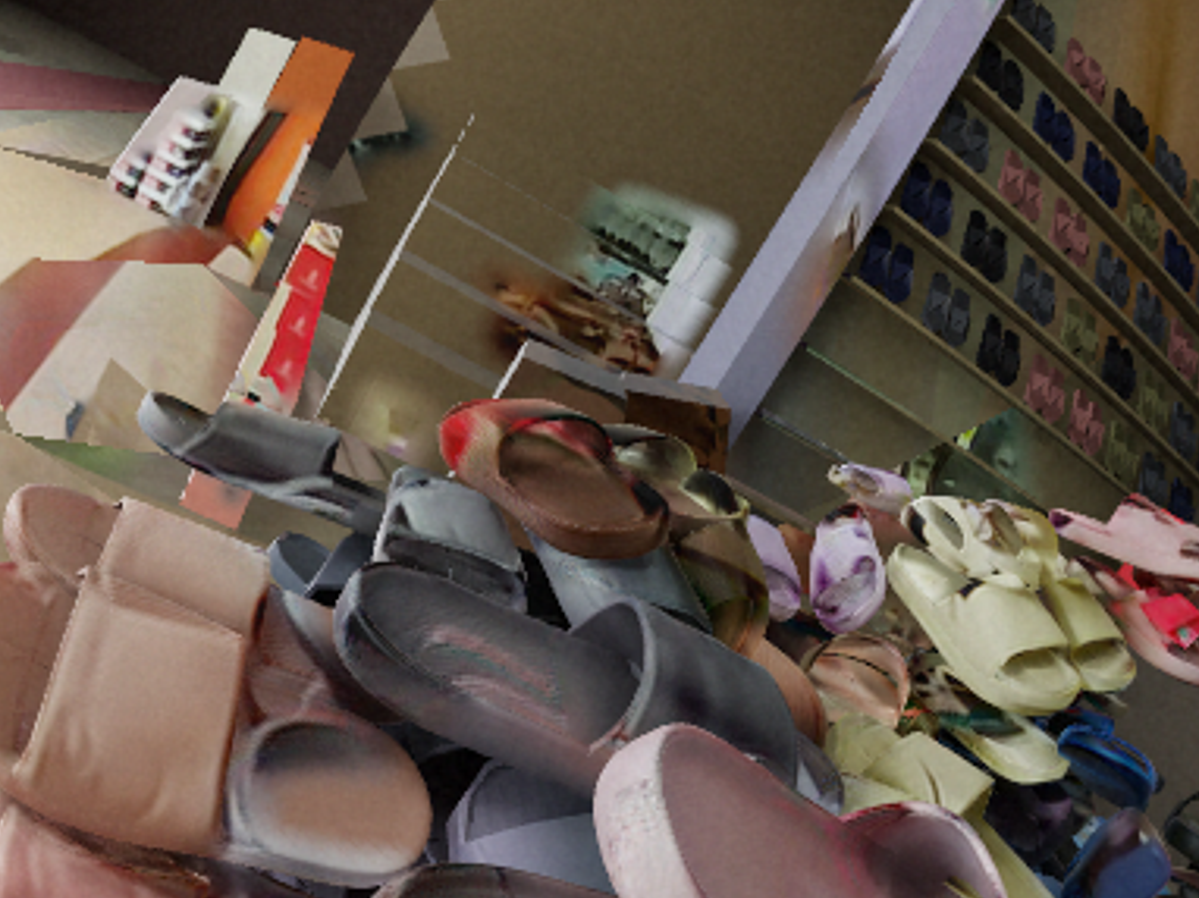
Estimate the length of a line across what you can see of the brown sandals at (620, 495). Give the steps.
True size: about 22.3 cm
Edges: (439, 444), (722, 524)
Size in the image = sqrt((722 - 439)^2 + (524 - 444)^2) = 294 px
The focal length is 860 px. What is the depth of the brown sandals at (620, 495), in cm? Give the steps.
Depth = focal length * true size / size in the image = 860 * 22.3 / 294 = 65.2 cm
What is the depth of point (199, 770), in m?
0.267
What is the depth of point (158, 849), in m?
0.276
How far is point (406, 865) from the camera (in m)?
0.330
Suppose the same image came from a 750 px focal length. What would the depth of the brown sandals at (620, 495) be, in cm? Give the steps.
Depth = focal length * true size / size in the image = 750 * 22.3 / 294 = 56.9 cm
